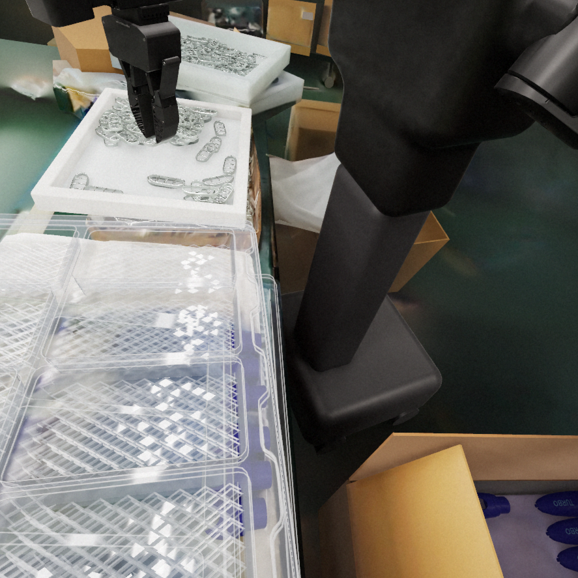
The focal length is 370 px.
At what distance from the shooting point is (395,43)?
0.451 m

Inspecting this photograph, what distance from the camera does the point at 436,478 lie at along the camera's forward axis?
0.409 metres

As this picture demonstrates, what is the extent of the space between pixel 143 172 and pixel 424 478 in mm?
593

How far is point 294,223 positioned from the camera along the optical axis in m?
1.297

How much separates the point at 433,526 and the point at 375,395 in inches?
25.59

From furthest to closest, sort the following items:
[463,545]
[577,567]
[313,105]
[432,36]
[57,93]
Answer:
1. [313,105]
2. [57,93]
3. [577,567]
4. [432,36]
5. [463,545]

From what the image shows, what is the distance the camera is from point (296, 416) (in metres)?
1.110

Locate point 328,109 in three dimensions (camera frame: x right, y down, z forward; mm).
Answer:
(224, -1011, 2055)

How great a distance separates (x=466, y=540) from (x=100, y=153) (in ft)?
2.382

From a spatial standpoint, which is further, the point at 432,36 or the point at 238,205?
the point at 238,205

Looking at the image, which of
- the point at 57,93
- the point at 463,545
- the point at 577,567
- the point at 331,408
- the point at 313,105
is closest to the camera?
the point at 463,545

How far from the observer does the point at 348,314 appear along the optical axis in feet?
2.804

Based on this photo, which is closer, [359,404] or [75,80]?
[75,80]

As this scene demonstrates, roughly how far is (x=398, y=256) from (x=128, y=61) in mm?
554

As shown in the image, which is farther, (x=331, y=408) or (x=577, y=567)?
(x=331, y=408)

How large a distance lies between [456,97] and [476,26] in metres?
0.067

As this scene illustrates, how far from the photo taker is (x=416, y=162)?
52.9 centimetres

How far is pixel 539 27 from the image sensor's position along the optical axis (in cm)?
32.6

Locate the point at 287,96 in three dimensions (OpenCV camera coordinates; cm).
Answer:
(-0.3, -48.9, 93.4)

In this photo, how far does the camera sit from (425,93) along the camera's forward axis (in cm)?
42.5

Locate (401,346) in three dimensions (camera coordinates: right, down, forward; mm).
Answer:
(360, 182, 1157)

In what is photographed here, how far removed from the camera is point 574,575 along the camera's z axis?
0.545 metres

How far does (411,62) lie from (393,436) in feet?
1.412
